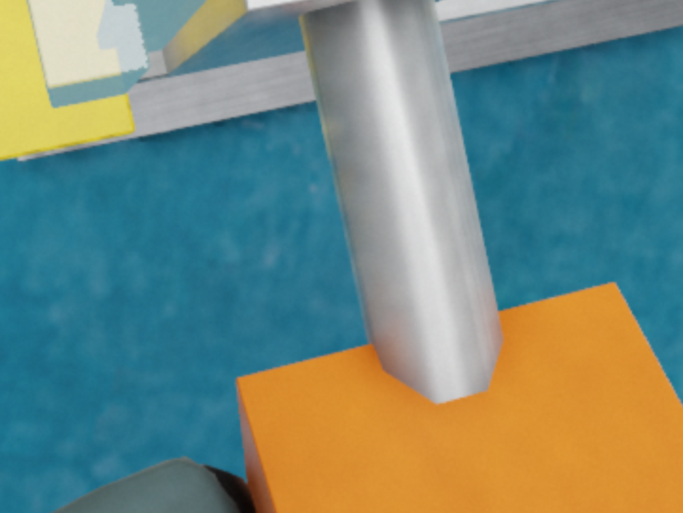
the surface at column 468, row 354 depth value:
104 mm.
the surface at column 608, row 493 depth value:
99 mm.
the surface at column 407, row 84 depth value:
102 mm.
